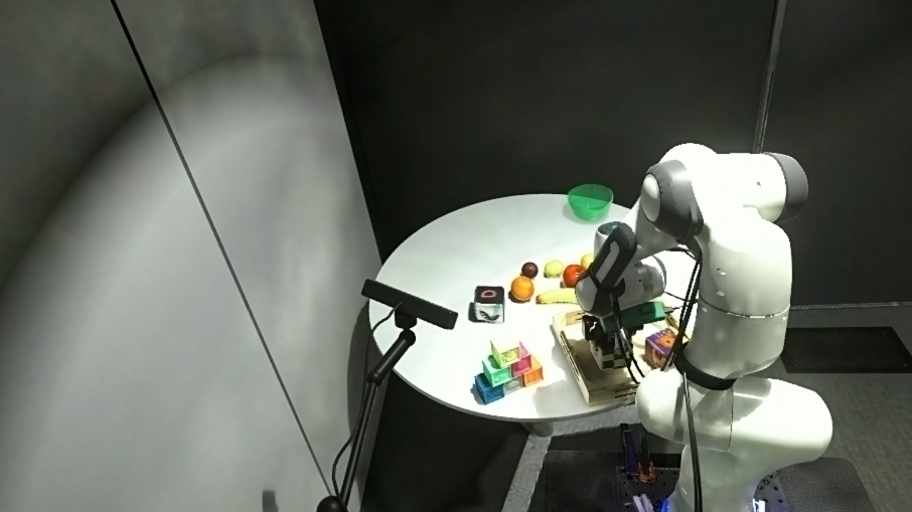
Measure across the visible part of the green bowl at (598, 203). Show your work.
Actual size ≈ 15.4 cm
Edges: (568, 203), (612, 203)
Apparent size = 612 - 568 = 44 px
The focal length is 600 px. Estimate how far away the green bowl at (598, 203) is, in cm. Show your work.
Depth = focal length * actual size / apparent size = 600 * 15.4 / 44 = 210.0 cm
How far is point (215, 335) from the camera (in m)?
1.252
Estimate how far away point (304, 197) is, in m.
1.762
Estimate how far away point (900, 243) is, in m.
2.263
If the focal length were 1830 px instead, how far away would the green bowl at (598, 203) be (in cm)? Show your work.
Depth = focal length * actual size / apparent size = 1830 * 15.4 / 44 = 640.5 cm
